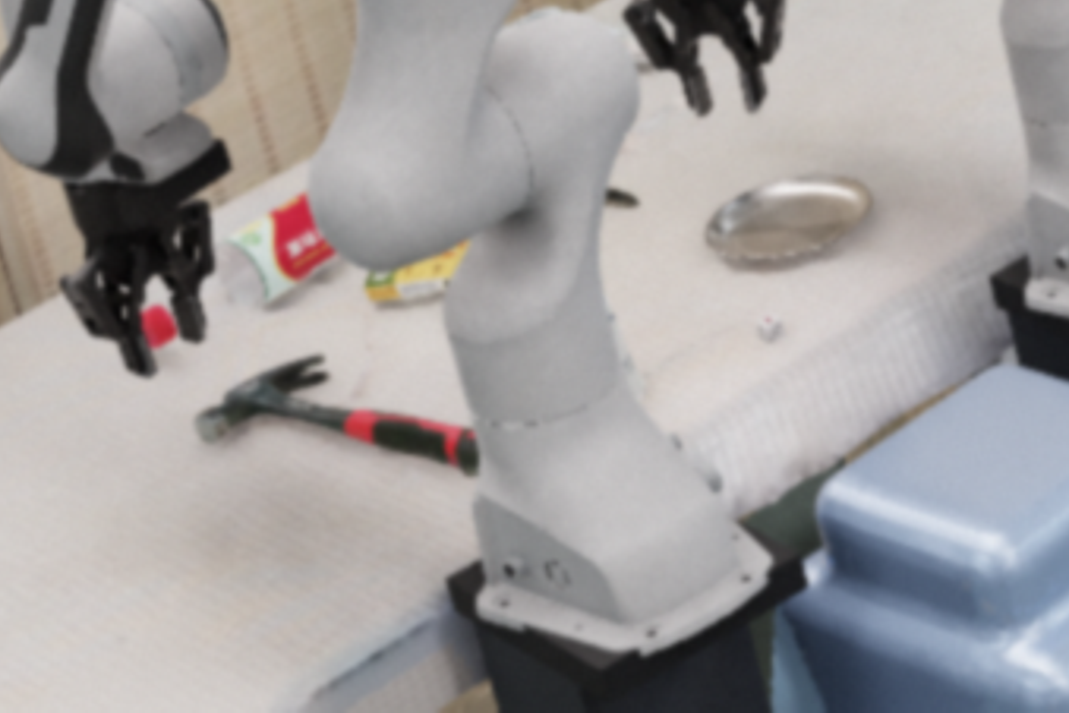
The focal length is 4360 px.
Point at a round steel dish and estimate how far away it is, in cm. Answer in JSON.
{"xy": [783, 216], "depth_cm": 357.3}
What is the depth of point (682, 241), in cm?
356.9
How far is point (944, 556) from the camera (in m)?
3.013
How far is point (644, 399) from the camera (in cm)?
333.0
